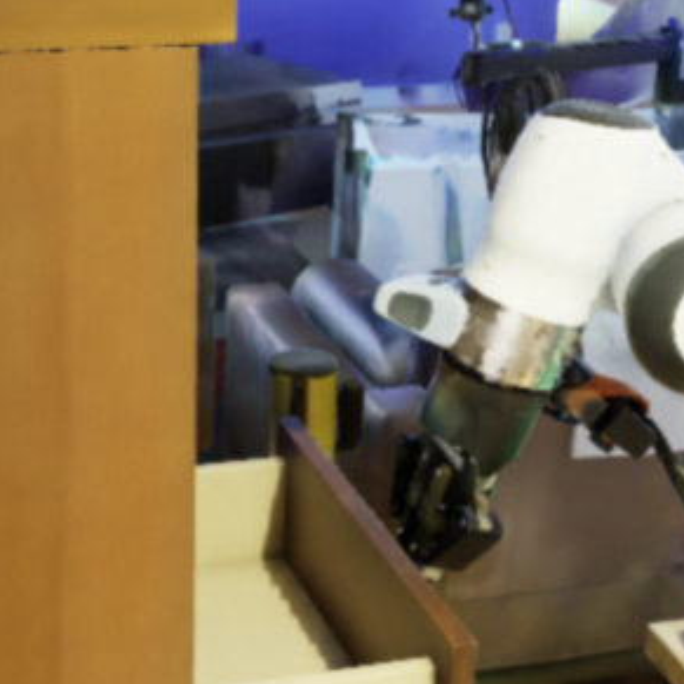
- What's the depth to the spot at <116, 534>? (in m) Just the number.
= 0.92
- depth from camera for the spot at <621, 527>
(in m) Just the number.
= 2.73
- depth from camera for the spot at <579, 555>
(in m) Just the number.
= 2.73
- please estimate depth for the spot at <367, 478>
(in m) Just the number.
= 2.59
- Quick check: how far is the spot at <142, 3> from the spot at <579, 555>? (in m) Just the number.
= 2.02
- The spot at <396, 367> from the spot at <621, 527>, distance? (in m) Just the number.
= 0.44
- Tell me how far into the scene the spot at <396, 367> sits, measured from the camera. (in m) Just the number.
= 2.86
- What's the depth of the spot at <142, 3> in this frame? (in m) Just the number.
= 0.83
